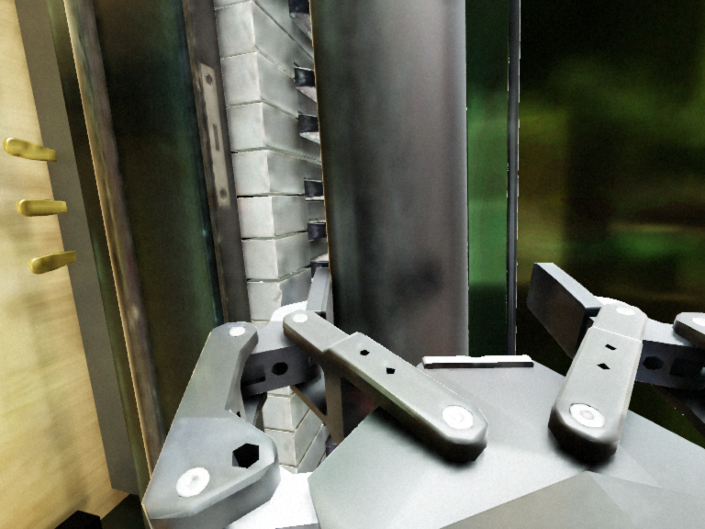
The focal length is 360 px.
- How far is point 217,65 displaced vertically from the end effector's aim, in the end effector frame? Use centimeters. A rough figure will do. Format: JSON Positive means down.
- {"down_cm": -9}
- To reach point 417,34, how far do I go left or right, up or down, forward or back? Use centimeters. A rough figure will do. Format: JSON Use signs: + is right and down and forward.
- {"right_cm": -1, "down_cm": -10, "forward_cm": 1}
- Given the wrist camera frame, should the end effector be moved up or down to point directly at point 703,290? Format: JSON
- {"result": "down"}
